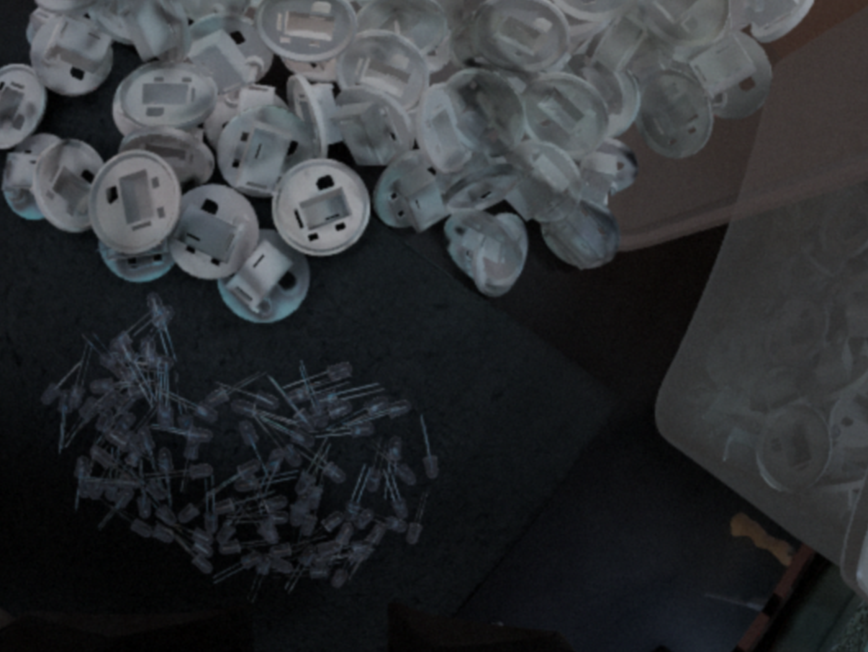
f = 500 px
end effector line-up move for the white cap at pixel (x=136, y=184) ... 65 mm left and 133 mm up.
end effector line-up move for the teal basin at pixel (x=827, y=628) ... 395 mm right and 164 mm down.
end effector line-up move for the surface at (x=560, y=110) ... 84 mm right and 165 mm up.
